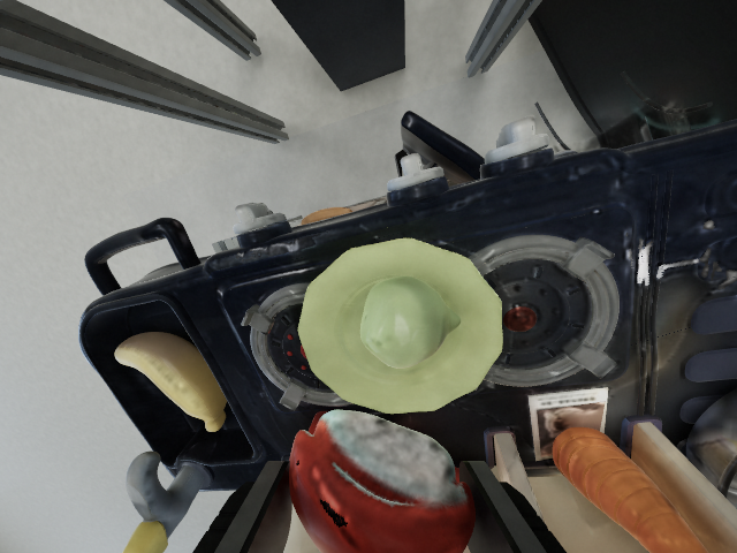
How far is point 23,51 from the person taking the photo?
186mm

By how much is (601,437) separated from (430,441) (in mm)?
129

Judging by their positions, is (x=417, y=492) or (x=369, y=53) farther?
(x=369, y=53)

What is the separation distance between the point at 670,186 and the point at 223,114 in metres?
0.48

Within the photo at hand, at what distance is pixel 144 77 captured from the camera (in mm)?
288

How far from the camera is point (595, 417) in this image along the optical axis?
14.8 cm

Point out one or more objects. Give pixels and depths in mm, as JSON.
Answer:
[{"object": "stove knob", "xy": [524, 135], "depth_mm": 109}, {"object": "yellow banana", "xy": [196, 379], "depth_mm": 180}, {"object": "green fruit", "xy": [411, 312], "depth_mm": 95}, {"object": "faucet", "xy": [172, 501], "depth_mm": 187}, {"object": "orange carrot", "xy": [632, 490], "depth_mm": 121}]

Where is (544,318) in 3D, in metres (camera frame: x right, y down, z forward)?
(0.084, 0.020, 0.126)

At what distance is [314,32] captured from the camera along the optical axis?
13.66 inches

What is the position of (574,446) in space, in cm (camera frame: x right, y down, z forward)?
(11.2, 9.2, 14.4)

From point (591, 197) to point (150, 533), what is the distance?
0.31 meters

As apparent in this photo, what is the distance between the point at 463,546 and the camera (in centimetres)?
6.4

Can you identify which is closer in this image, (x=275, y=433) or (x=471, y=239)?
(x=471, y=239)

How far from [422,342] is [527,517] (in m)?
0.05

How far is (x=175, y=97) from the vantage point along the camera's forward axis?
31.0cm

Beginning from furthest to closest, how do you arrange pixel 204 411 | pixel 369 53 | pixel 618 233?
1. pixel 369 53
2. pixel 204 411
3. pixel 618 233

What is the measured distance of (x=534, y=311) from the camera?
0.13 meters

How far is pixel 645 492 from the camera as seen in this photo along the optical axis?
0.391 ft
